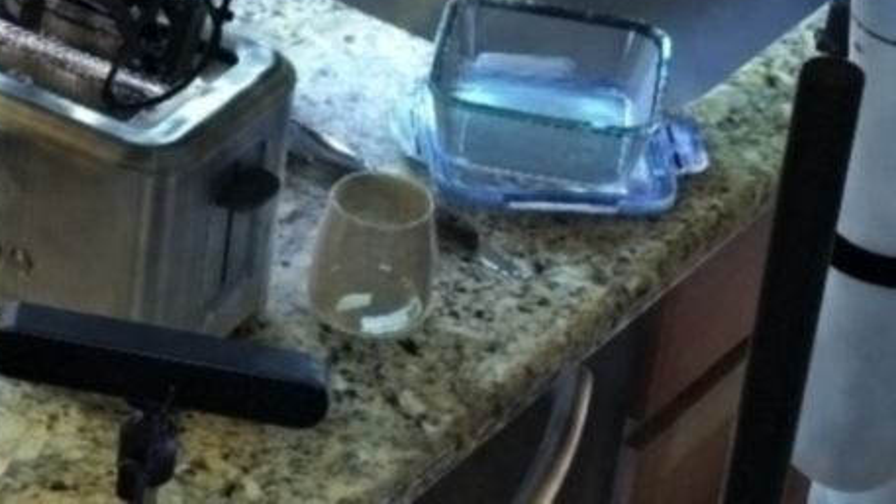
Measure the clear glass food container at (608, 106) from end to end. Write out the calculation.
Physical size ≈ 16.3 cm
Opposite edges: (429, 72), (662, 111)
Apparent size = √((662 − 429)² + (111 − 72)²) = 236 px
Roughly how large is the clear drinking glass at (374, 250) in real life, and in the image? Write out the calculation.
Physical size ≈ 10.9 cm
Opposite edges: (364, 335), (384, 172)
Apparent size = √((384 − 364)² + (335 − 172)²) = 164 px
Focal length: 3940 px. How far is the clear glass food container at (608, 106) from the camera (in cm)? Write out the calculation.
Depth = focal length × physical size ÷ apparent size = 3940 × 16.3 ÷ 236 = 272.1 cm
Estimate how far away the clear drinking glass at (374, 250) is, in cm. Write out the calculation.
Depth = focal length × physical size ÷ apparent size = 3940 × 10.9 ÷ 164 = 261.9 cm
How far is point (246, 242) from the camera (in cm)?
250.8
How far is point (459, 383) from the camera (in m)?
2.545
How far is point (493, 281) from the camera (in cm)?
265.2
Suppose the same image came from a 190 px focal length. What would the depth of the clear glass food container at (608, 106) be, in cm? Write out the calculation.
Depth = focal length × physical size ÷ apparent size = 190 × 16.3 ÷ 236 = 13.1 cm
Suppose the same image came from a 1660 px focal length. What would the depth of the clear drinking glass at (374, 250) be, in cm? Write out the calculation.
Depth = focal length × physical size ÷ apparent size = 1660 × 10.9 ÷ 164 = 110.3 cm
